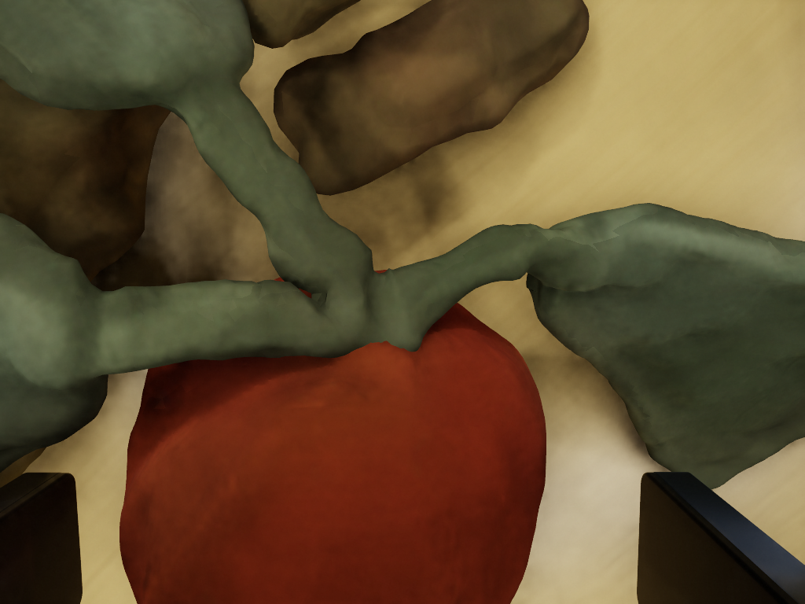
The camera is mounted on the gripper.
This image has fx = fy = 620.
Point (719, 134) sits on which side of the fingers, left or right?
right
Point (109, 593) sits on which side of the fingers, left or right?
left
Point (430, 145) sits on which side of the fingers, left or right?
right
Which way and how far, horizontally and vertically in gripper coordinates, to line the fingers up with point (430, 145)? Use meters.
0.012m right; 0.063m up
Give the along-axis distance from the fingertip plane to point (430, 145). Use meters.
approximately 0.014m
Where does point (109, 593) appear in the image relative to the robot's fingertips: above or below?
below
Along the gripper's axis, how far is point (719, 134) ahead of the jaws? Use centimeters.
approximately 3.7cm
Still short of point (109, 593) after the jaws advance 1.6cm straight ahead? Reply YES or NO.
YES
